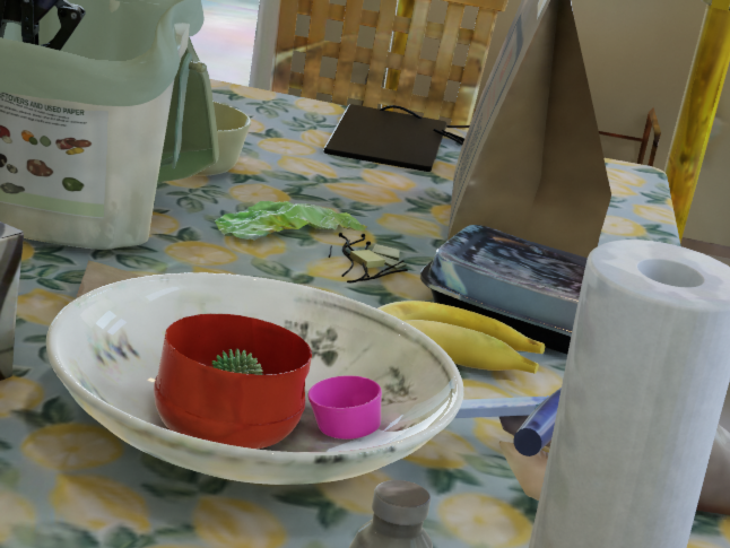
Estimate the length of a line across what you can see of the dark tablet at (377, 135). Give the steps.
True size ~ 14.9 cm
Edge pixels: (335, 128), (439, 146)
Size in pixels = sqrt((439 - 335)**2 + (146 - 128)**2) = 106 px
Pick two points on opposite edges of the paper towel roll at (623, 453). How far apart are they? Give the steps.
True size ~ 9.7 cm
Edge pixels: (551, 438), (706, 471)
Size in pixels = sqrt((706 - 551)**2 + (471 - 438)**2) = 158 px
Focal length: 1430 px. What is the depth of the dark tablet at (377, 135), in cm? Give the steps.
Distance from the camera = focal length * true size / size in pixels = 1430 * 14.9 / 106 = 201.0 cm
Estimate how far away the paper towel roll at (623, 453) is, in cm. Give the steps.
Distance from the camera = focal length * true size / size in pixels = 1430 * 9.7 / 158 = 87.8 cm
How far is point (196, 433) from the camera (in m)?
1.106
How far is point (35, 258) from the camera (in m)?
1.432
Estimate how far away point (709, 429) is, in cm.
86.7
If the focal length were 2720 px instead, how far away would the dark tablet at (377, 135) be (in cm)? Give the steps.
Distance from the camera = focal length * true size / size in pixels = 2720 * 14.9 / 106 = 382.3 cm
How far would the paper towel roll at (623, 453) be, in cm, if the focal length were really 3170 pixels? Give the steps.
Distance from the camera = focal length * true size / size in pixels = 3170 * 9.7 / 158 = 194.6 cm
